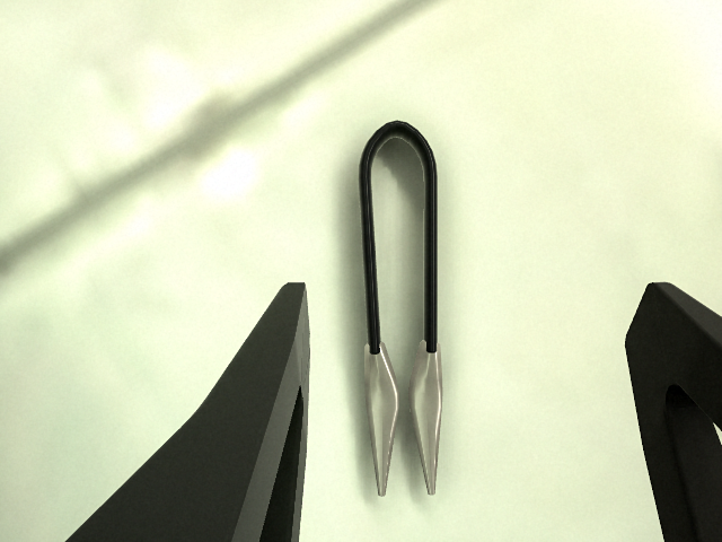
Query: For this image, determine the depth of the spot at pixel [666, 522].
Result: 9.3cm or so.
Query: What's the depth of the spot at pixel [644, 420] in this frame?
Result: It's roughly 9.8cm from the lens.
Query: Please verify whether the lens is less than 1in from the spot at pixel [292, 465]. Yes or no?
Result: no
